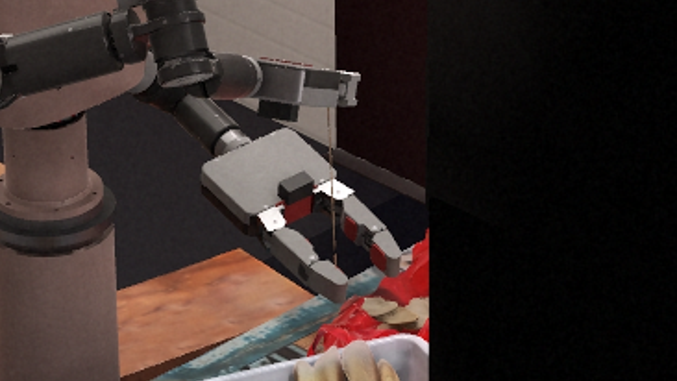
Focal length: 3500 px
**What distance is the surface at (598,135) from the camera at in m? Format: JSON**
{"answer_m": 2.60}

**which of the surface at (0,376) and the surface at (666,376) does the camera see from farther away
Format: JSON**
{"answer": "surface at (0,376)"}

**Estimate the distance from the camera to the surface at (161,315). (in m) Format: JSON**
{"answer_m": 4.95}

